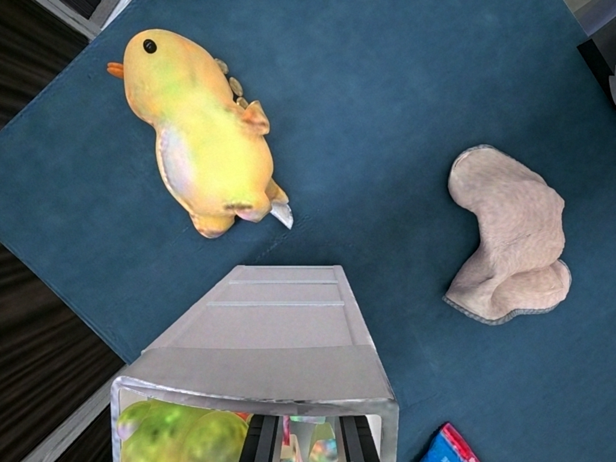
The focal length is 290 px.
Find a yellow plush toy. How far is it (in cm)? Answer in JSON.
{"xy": [212, 182], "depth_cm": 27.5}
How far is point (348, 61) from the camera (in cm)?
33.8
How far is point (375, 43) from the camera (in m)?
0.336
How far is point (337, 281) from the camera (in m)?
0.297
